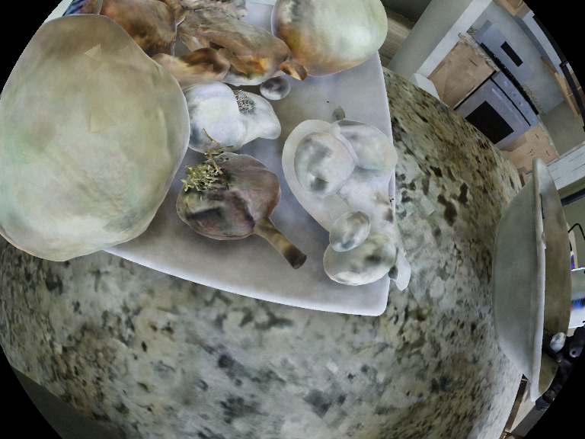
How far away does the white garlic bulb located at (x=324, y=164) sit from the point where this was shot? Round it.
around 8 centimetres

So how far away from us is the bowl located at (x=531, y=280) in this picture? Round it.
around 7 centimetres

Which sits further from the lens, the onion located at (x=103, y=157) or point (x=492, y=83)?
point (x=492, y=83)

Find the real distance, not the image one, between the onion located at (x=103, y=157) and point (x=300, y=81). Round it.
around 16 centimetres

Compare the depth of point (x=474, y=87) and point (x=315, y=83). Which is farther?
point (x=474, y=87)

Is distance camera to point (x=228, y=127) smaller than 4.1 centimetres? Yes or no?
no

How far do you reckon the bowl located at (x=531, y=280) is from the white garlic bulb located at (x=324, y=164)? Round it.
around 13 centimetres

